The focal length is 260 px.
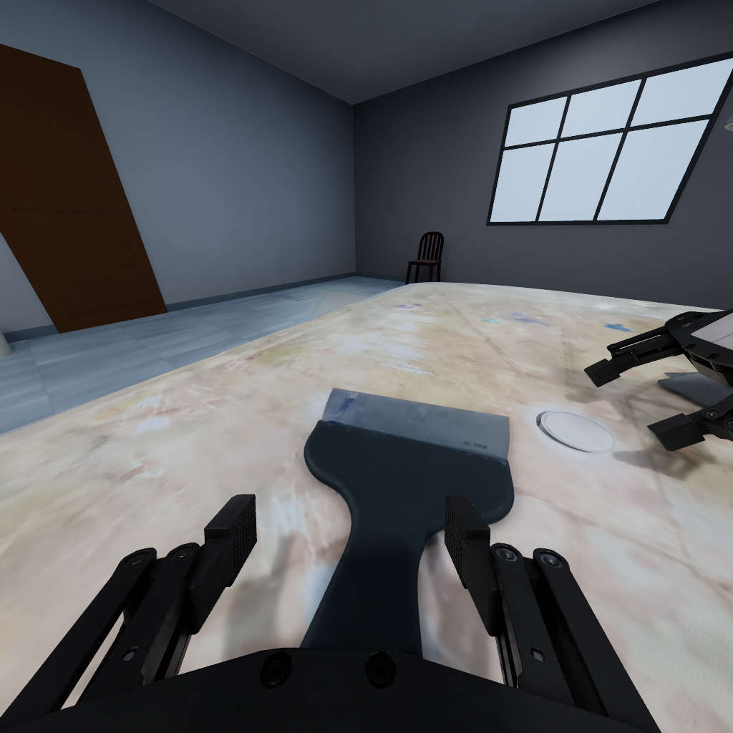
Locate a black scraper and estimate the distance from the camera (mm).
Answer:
(419, 467), 175 mm

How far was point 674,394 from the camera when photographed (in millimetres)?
268

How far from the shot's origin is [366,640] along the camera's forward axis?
0.320 ft

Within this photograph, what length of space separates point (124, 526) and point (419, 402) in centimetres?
22.0

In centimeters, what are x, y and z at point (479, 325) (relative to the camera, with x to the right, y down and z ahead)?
(19.9, -7.3, 46.1)

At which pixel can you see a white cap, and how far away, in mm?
(557, 428), 221 mm

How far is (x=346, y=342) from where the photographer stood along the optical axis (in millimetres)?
391

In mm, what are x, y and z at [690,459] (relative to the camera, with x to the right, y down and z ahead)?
(238, 68, 192)

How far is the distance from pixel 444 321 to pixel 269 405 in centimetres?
35.4

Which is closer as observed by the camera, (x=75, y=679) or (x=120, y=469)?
(x=75, y=679)

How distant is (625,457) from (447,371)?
0.162 meters

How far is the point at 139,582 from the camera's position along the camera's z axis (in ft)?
0.199

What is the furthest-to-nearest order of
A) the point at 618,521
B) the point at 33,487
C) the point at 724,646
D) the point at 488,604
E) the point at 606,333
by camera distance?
1. the point at 606,333
2. the point at 33,487
3. the point at 618,521
4. the point at 724,646
5. the point at 488,604

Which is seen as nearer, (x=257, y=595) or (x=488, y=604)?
(x=488, y=604)

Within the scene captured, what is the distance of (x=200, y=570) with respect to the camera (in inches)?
2.59

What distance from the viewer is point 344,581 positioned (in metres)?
0.115

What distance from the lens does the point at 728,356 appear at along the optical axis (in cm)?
15.9

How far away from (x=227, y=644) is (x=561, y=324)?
22.48 inches

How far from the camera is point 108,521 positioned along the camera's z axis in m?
0.151
